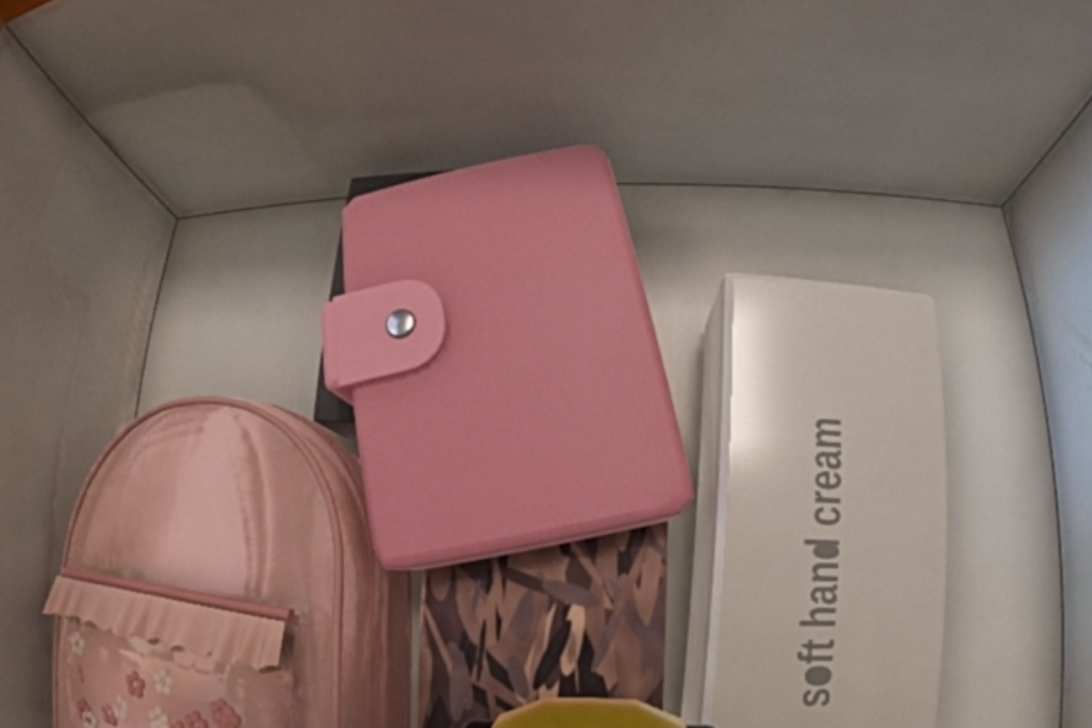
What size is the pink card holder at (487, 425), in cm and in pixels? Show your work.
True span ≈ 7.2 cm
Edge pixels: (341, 398), (653, 323)
Apparent span = √((653 − 341)² + (398 − 323)²) = 321 px
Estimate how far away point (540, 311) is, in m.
0.139
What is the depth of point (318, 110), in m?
0.150
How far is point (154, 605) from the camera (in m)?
0.107
